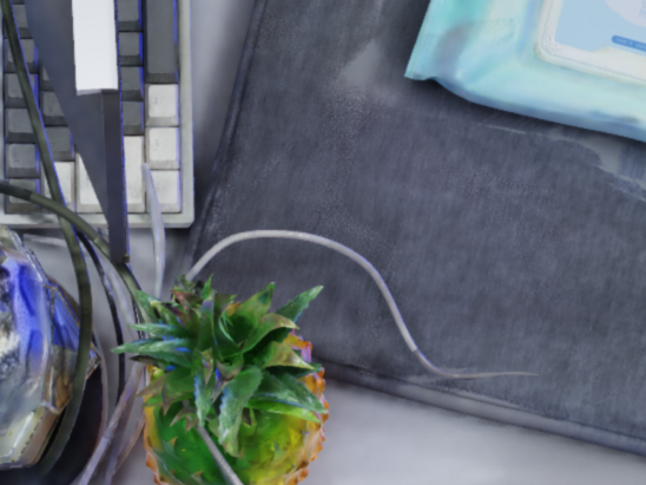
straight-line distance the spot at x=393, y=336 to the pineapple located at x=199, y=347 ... 0.6 ft
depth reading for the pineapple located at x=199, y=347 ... 5.3 ft
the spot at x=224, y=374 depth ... 5.2 ft
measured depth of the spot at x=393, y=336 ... 5.8 ft
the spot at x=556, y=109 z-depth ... 5.8 ft
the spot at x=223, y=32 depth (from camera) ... 6.0 ft
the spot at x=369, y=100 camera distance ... 5.9 ft
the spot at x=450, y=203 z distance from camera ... 5.9 ft
